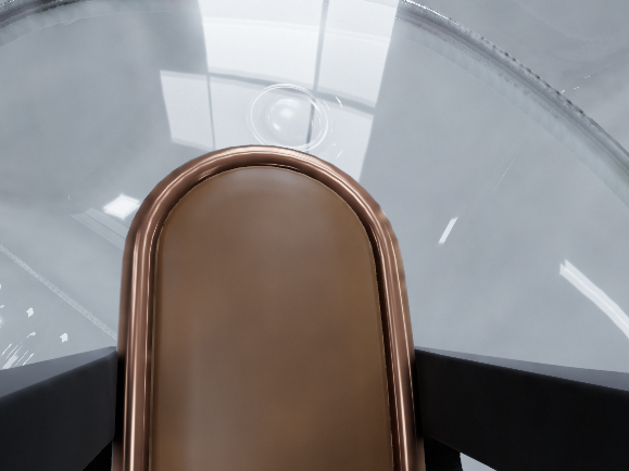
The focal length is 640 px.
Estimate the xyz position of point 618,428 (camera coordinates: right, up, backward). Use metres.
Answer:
(0.021, -0.012, -0.039)

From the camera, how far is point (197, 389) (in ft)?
0.229

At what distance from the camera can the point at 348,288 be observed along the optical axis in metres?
0.079

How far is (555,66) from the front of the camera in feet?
1.454

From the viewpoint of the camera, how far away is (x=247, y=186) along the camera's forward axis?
0.084 meters

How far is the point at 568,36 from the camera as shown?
431 mm

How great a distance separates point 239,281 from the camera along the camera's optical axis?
0.077 metres

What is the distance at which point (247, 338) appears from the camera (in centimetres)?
7.4

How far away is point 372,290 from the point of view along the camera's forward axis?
80 millimetres

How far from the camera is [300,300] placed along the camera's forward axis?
0.077 metres

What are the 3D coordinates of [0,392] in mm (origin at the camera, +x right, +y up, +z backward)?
(-20, -10, -36)
